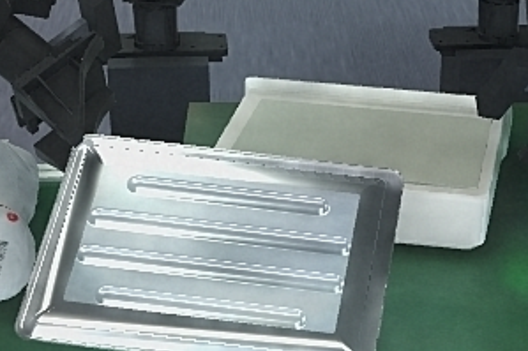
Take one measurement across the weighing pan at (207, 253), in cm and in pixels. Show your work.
Actual span ≈ 33.5 cm
Opposite edges: (44, 234), (388, 277)
Span in pixels = √((388 - 44)² + (277 - 234)²) = 347 px
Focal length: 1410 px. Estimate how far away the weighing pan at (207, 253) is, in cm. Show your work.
Distance from the camera = focal length × actual span / span in pixels = 1410 × 33.5 / 347 = 136.1 cm
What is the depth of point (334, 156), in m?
1.545
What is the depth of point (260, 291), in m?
1.327
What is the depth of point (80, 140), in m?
1.351
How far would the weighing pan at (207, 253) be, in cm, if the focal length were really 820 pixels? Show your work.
Distance from the camera = focal length × actual span / span in pixels = 820 × 33.5 / 347 = 79.2 cm
